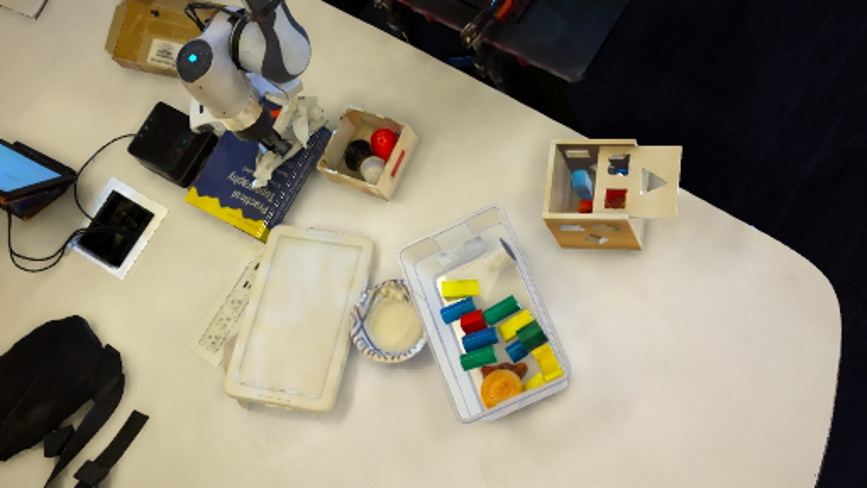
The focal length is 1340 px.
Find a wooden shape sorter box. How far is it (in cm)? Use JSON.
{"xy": [561, 224], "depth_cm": 224.0}
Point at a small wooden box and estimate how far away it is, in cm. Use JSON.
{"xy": [364, 122], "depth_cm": 248.1}
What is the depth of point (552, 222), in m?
2.167
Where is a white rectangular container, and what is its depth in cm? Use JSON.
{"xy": [319, 305], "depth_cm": 234.9}
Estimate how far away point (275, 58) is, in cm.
214.1
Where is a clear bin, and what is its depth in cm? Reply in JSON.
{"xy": [422, 282], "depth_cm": 227.3}
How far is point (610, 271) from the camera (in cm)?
223.9
